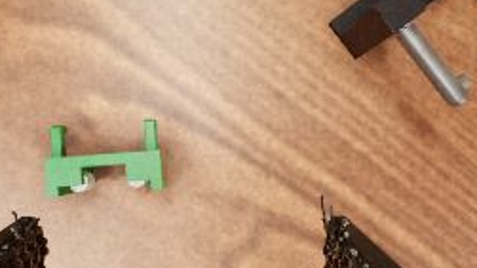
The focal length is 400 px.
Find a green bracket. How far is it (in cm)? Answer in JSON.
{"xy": [75, 168], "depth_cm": 19.9}
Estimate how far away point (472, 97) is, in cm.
23.4
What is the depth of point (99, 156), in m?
0.199
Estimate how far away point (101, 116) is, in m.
0.226
